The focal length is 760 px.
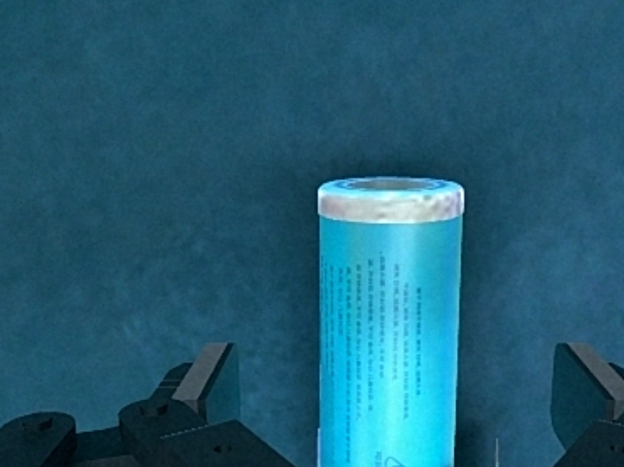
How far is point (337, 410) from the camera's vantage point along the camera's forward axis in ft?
0.764

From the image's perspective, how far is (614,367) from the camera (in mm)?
164

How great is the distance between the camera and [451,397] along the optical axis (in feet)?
0.770

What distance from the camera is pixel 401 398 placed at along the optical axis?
22.4 cm

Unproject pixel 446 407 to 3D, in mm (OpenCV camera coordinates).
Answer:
(42, 55, 232)

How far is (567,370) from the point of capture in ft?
0.532

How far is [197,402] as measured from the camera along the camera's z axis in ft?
0.463

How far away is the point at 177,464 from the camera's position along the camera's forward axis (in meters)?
0.107

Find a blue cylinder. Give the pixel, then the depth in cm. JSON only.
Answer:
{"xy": [379, 227], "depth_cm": 21.5}

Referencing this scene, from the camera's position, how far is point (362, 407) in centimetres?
22.6

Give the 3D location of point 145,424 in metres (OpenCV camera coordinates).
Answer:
(-0.028, 0.033, 0.128)
